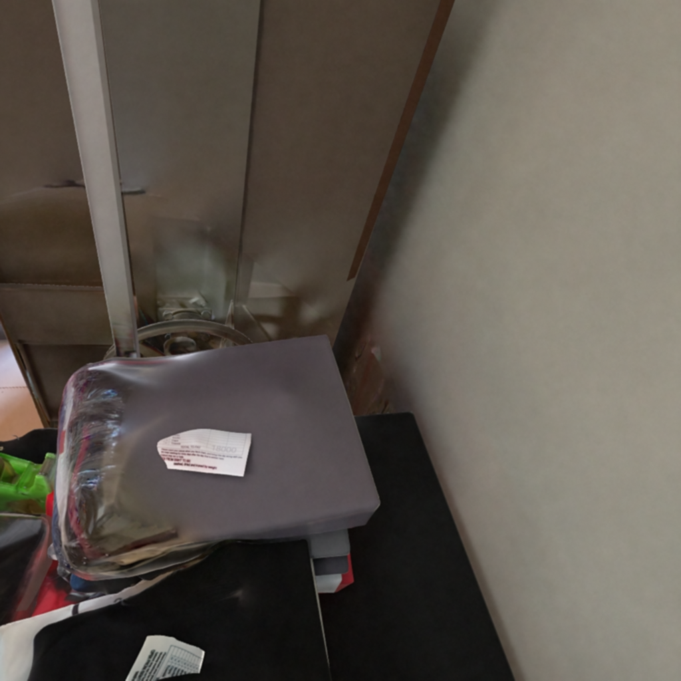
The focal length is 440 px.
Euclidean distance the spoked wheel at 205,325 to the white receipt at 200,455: 44 cm
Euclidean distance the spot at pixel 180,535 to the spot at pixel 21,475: 39 cm
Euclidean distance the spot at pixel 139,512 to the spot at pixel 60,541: 10 cm
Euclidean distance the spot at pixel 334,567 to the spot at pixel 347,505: 13 cm
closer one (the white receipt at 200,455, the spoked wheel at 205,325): The white receipt
